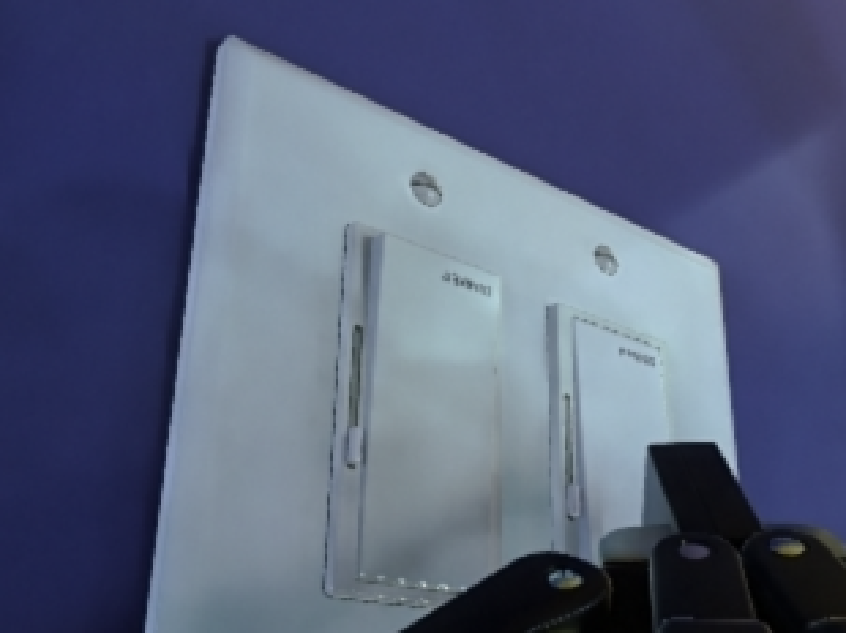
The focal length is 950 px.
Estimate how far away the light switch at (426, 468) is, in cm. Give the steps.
Real span ≈ 6.0 cm
Edges: (421, 588), (437, 251)
Span in pixels = √((437 - 421)² + (588 - 251)²) = 337 px
Depth = focal length × real span / span in pixels = 950 × 6.0 / 337 = 16.9 cm
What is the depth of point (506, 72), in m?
0.214
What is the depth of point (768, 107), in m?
0.286
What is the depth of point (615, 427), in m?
0.190
